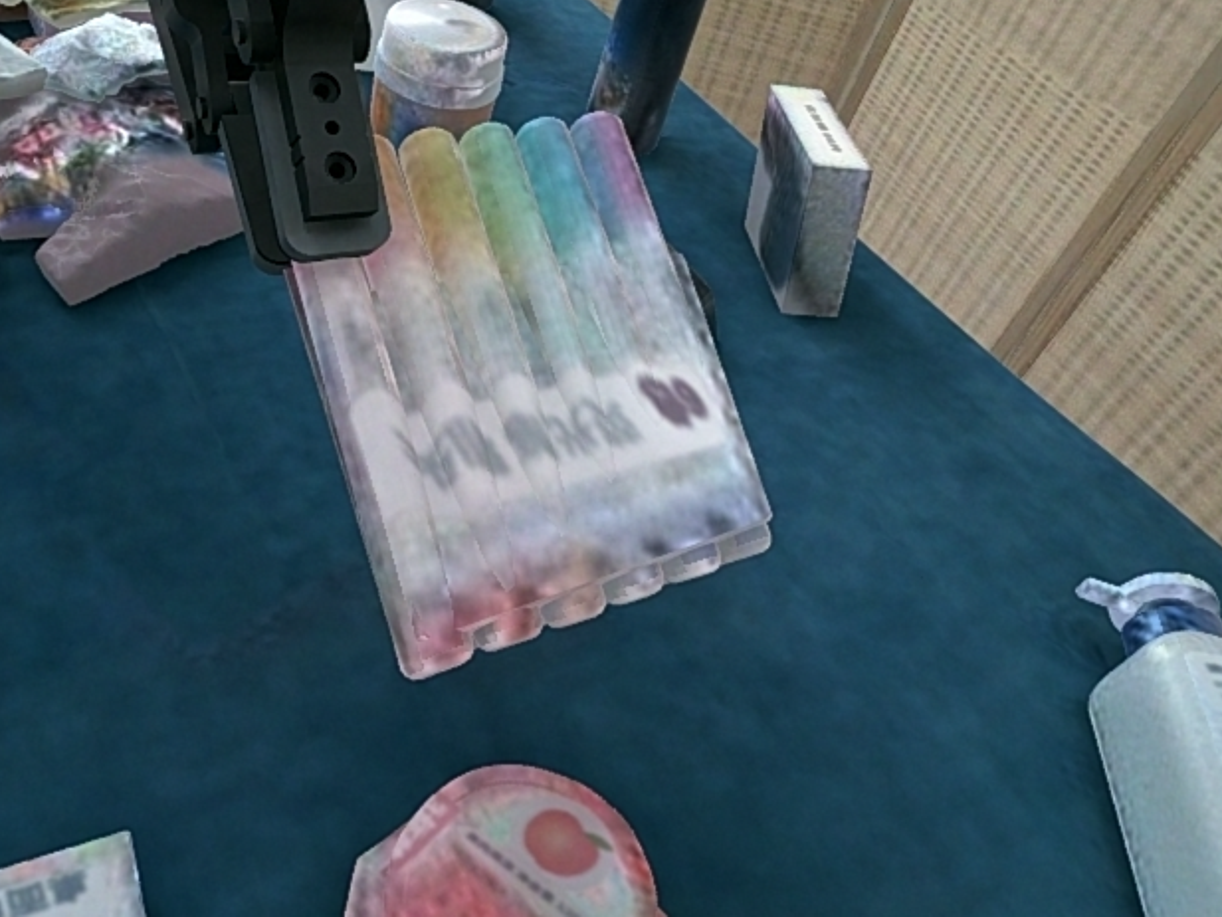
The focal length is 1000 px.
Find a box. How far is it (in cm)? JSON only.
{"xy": [807, 274], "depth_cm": 54.3}
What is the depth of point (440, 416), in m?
0.199
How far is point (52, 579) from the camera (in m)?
0.347
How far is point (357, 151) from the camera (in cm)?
19.5
